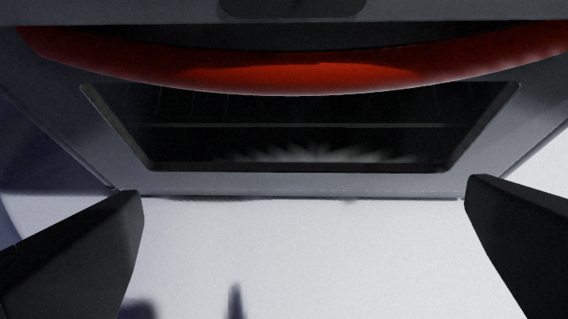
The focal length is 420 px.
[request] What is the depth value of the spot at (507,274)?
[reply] 97 mm
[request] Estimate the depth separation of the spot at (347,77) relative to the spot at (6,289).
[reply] 131 mm
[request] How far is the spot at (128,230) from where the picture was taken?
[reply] 98 mm
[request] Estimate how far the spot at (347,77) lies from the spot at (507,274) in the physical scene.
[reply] 116 mm
